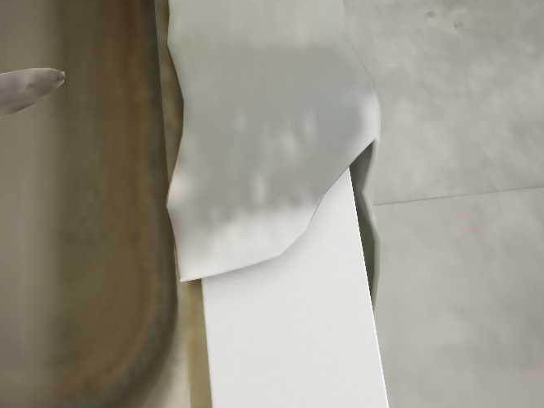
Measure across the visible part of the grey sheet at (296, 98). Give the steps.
Real span ≈ 7.0 cm
Edges: (181, 98), (379, 98)
Span in the image = 379 − 181 = 198 px
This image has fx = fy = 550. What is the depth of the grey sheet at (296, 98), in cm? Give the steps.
Depth = focal length × real span / span in the image = 550 × 7.0 / 198 = 19.4 cm
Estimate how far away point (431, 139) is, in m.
1.11
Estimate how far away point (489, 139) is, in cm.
112.1
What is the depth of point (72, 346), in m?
0.38
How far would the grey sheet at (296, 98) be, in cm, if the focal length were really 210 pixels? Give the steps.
Depth = focal length × real span / span in the image = 210 × 7.0 / 198 = 7.4 cm
